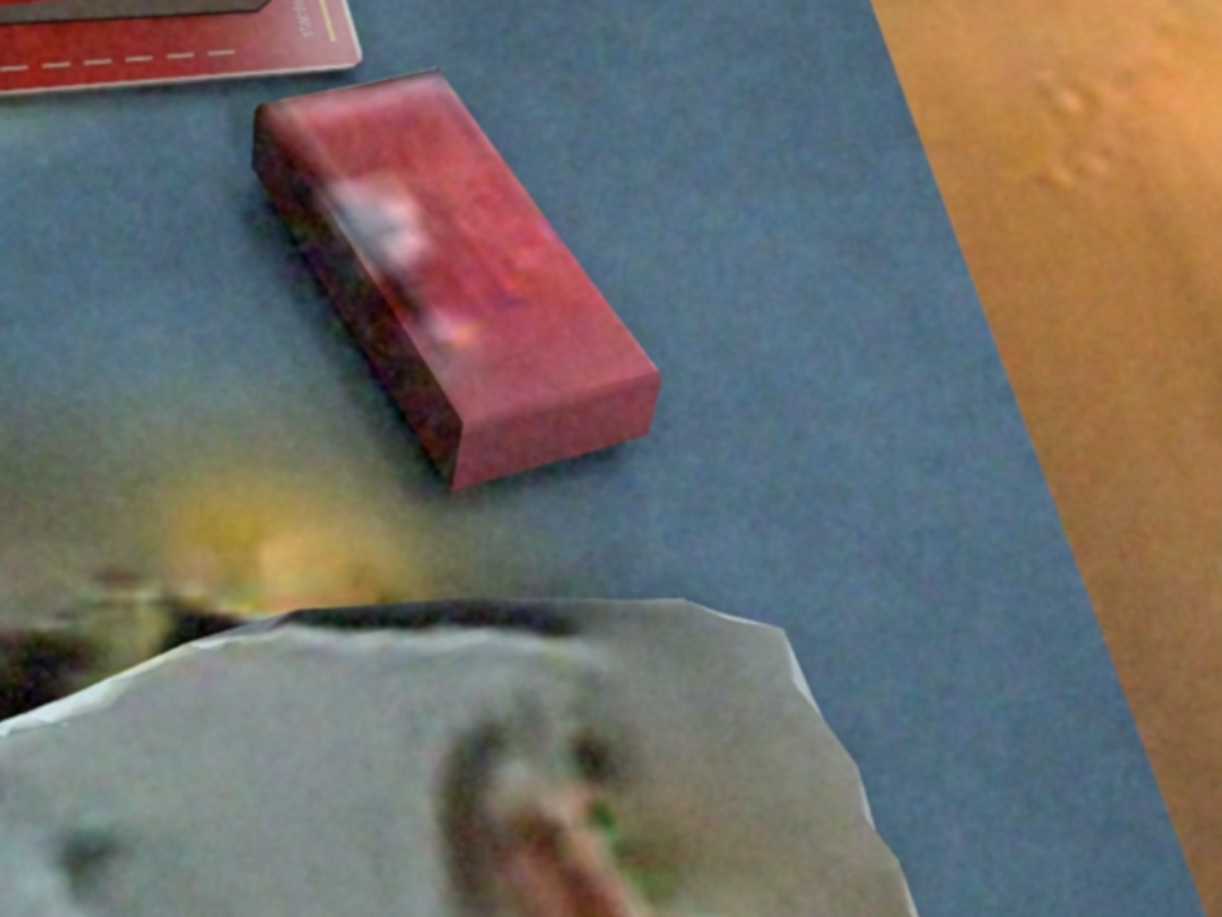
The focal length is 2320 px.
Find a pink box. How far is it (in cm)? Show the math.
Location: (482, 317)
Opposite edges: (353, 332), (542, 214)
Size in the image = √((542 - 353)² + (332 - 214)²) = 223 px
True size ≈ 3.8 cm
Depth = focal length · true size / size in the image = 2320 · 3.8 / 223 = 39.5 cm
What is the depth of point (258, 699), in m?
0.317
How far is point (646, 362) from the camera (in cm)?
38.0
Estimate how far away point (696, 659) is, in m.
0.324
